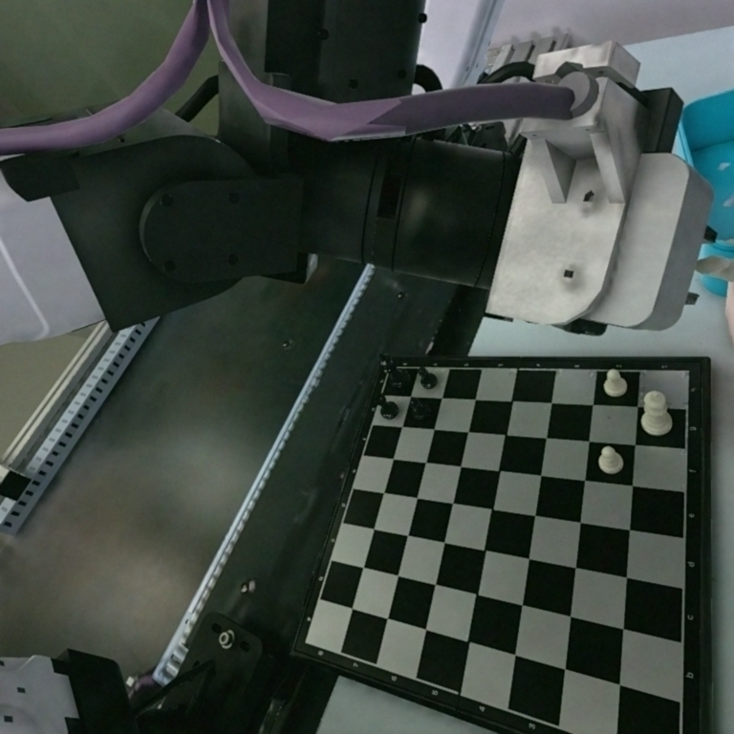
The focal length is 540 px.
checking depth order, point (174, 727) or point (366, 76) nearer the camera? Point (366, 76), by the look of it.
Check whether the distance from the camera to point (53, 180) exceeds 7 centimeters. Yes
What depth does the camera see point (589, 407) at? 43.0 centimeters or so.
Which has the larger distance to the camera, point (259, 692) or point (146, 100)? Point (259, 692), I'd say.
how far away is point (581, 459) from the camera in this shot The camera is 41.1 centimeters from point (581, 459).
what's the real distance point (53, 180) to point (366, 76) Best guess: 11.0 centimeters.
